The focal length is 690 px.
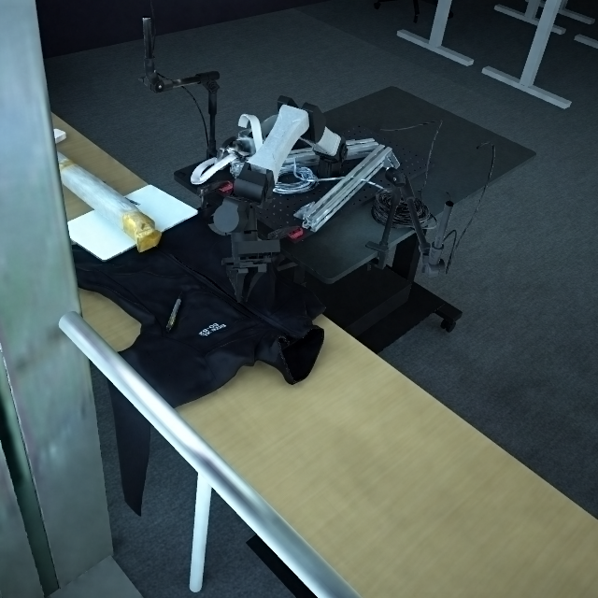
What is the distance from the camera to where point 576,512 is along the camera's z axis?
4.142ft

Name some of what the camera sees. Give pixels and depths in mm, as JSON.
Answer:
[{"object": "white roll", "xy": [139, 233], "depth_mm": 1627}]

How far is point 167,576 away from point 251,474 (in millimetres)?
739

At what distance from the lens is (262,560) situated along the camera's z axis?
73.55 inches

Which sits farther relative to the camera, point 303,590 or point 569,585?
point 303,590

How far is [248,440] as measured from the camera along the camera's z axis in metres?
1.307

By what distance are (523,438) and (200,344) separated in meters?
1.330

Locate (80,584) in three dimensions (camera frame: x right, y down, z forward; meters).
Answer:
(-0.555, 0.726, 1.755)

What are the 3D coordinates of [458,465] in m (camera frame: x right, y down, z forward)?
(0.303, 0.318, 1.314)

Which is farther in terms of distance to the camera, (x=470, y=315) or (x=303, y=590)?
(x=470, y=315)

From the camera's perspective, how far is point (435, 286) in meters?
2.872

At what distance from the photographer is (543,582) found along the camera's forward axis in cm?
115.0

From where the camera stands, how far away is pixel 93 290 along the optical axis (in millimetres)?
1542

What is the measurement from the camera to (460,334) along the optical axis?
8.729 ft

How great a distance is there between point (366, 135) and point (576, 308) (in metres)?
1.293

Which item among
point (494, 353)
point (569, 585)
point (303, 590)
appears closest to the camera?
point (569, 585)

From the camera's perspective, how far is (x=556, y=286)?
2.962 m

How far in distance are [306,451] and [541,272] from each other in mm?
2062
